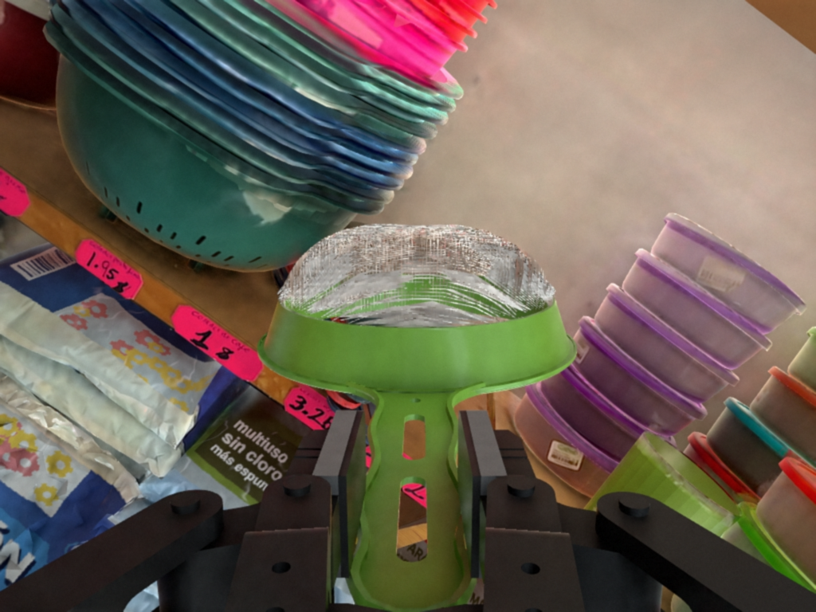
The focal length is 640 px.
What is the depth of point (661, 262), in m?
0.509
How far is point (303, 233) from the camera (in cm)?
41.4
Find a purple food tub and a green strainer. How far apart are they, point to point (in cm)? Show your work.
Purple food tub: at (650, 342), depth ≈ 50.3 cm
Green strainer: at (311, 353), depth ≈ 25.3 cm
Gap across the image ≈ 23.0 cm
Depth gap = 50.3 - 25.3 = 25.0 cm
Distance = √(gap across the image² + depth gap²) = √(23.0² + 25.0²) = 34.0 cm
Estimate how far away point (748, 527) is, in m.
0.405
